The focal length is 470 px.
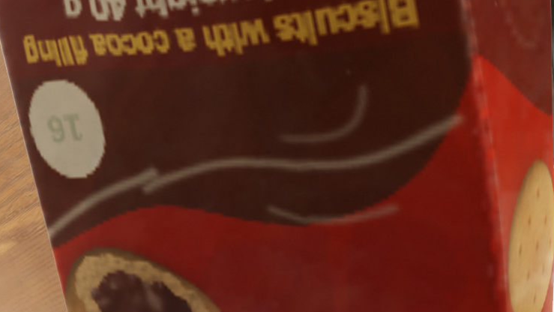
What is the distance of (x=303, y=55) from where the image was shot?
0.046m

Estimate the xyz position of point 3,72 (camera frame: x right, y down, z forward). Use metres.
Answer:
(-0.184, -0.056, 0.324)

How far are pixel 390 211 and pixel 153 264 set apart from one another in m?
0.030

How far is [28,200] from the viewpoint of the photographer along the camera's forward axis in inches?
13.28

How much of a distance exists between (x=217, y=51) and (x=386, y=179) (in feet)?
0.071

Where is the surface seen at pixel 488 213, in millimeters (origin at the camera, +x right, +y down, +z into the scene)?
(20, 5, 43)

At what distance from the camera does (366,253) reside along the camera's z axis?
0.159 feet

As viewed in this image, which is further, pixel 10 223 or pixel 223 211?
pixel 10 223

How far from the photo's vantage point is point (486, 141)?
43mm

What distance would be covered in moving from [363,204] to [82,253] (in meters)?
0.038

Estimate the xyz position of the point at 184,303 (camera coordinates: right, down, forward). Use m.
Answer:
(-0.011, 0.018, 0.057)

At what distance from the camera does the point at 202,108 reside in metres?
0.050

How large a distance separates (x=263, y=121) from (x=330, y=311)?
0.022 metres

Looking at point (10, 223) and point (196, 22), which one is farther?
point (10, 223)

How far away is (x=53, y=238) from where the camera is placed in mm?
63

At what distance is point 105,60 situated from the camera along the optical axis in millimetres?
53

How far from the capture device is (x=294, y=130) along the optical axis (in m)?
0.048

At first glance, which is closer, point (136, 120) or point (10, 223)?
point (136, 120)

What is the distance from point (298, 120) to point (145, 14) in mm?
20

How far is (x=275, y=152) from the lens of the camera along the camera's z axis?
0.049 metres

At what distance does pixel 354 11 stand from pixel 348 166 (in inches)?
0.59
